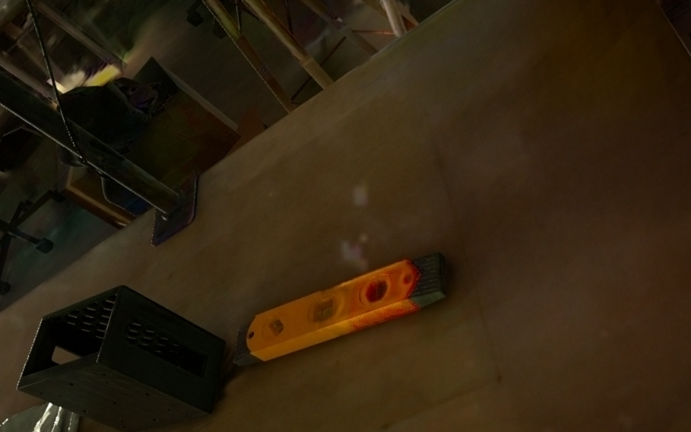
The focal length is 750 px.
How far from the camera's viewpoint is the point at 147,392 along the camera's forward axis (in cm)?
69.5

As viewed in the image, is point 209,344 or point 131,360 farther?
point 209,344

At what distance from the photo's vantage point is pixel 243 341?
0.729 meters

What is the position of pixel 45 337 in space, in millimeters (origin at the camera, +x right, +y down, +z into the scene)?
(-301, 122, 757)

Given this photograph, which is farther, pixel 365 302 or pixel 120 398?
pixel 120 398

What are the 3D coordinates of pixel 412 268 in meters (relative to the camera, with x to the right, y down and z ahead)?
(0.056, 0.044, 0.629)

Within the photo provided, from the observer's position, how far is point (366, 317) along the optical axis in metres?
0.642

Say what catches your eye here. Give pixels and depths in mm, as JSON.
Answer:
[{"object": "black box", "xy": [150, 398], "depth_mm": 707}]

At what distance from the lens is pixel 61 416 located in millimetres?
883

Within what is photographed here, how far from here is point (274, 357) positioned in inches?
27.97

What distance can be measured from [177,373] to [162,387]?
0.023 metres

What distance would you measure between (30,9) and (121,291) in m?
0.306

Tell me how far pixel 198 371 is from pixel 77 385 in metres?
0.120

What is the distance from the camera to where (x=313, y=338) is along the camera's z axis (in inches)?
26.63

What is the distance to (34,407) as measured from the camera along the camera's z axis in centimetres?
94.0

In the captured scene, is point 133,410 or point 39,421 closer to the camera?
point 133,410

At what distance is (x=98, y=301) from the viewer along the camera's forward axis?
71.4cm

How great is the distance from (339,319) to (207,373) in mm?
168
